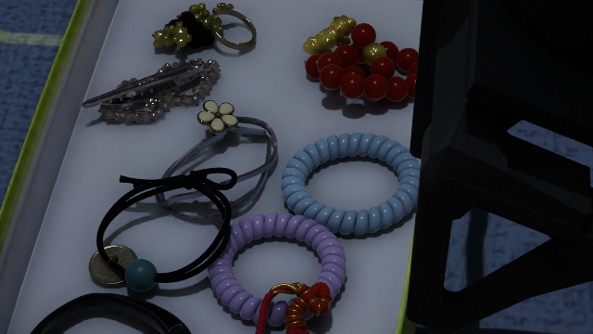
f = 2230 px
Distance (the purple coil hair tie seen at (319, 238), point (132, 75)): 137 mm
range the light blue coil hair tie seen at (299, 161) to the black hair tie seen at (121, 261): 83 mm
camera-to-beaded hair clip seen at (106, 100) distance: 914 mm
the light blue coil hair tie seen at (299, 161) distance from lens: 883 mm
the gold ring seen at (222, 8) to the flower hair accessory seen at (227, 122) dist: 74 mm
camera depth of the red bead bracelet seen at (337, 65): 918 mm
measured depth of the gold ring seen at (222, 8): 953 mm
